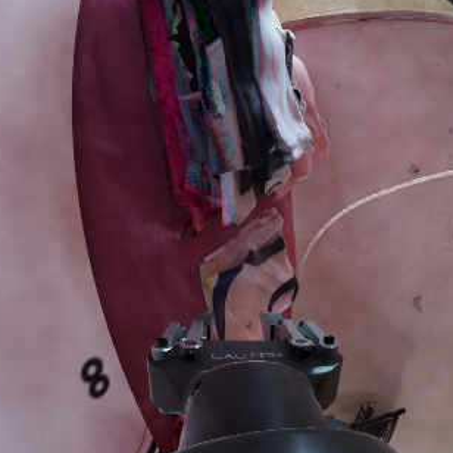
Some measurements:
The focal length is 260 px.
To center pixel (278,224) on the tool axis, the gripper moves seventy-two millimetres right and eighty-nine millimetres up.
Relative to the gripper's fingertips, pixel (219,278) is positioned sixteen millimetres left, twenty-seven millimetres up and thirty-five millimetres forward.
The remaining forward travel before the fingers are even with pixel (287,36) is six millimetres.
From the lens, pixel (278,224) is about four hundred two millimetres away.
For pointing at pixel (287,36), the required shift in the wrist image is up.
